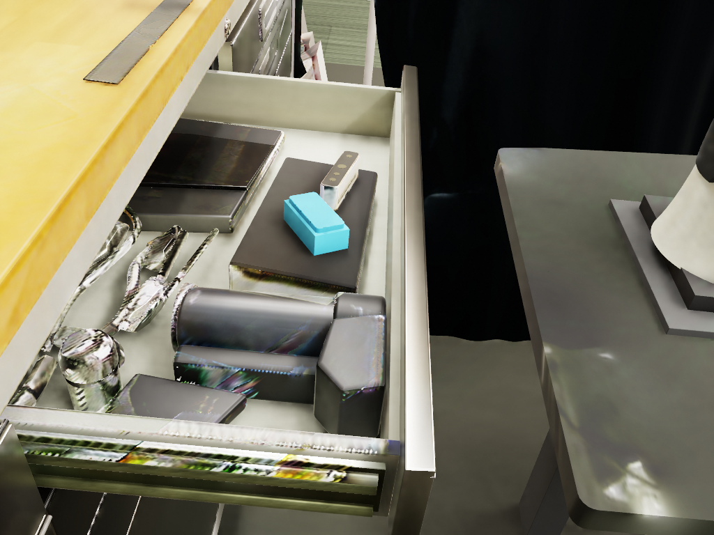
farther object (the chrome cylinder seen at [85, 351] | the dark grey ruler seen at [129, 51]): The dark grey ruler
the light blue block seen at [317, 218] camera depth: 0.549 m
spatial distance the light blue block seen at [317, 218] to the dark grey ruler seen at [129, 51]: 0.206 m
